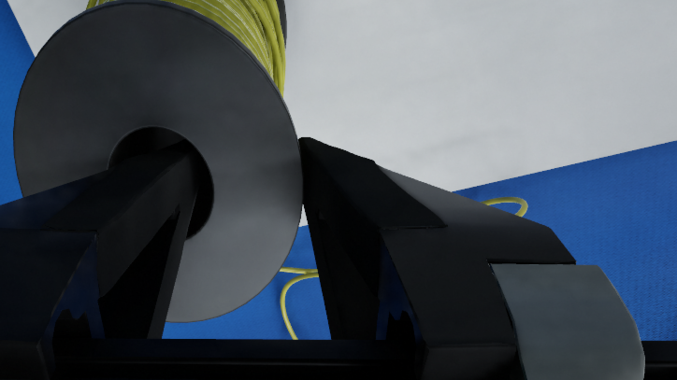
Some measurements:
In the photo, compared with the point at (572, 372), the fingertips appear higher.
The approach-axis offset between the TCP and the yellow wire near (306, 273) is 9.7 centimetres.
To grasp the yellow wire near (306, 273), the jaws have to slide right.
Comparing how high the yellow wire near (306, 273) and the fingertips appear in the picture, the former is lower.
